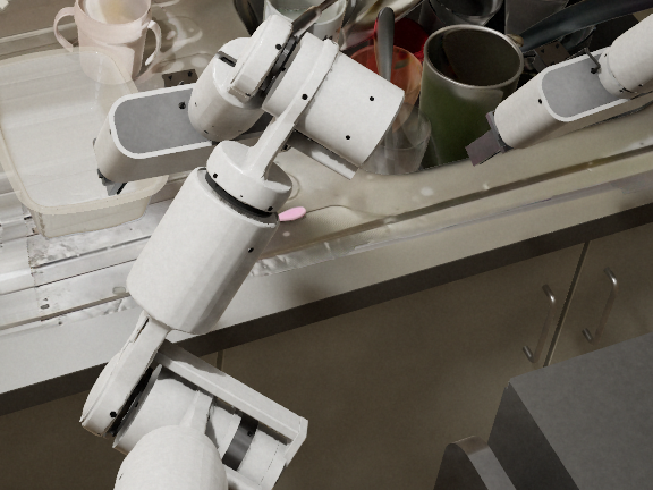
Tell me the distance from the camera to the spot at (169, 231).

about 1.21 meters

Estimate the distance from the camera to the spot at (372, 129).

about 1.17 meters

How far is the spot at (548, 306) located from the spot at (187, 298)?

about 0.88 meters

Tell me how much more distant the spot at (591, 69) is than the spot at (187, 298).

about 0.31 meters

